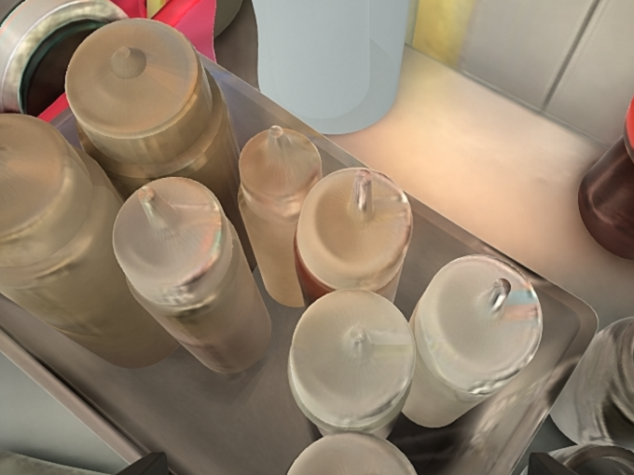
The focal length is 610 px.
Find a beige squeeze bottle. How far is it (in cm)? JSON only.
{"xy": [153, 232], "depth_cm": 22.9}
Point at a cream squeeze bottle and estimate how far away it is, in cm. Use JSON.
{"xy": [489, 323], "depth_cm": 21.9}
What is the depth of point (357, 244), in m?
0.23
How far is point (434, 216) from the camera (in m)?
0.29
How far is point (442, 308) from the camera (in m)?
0.23
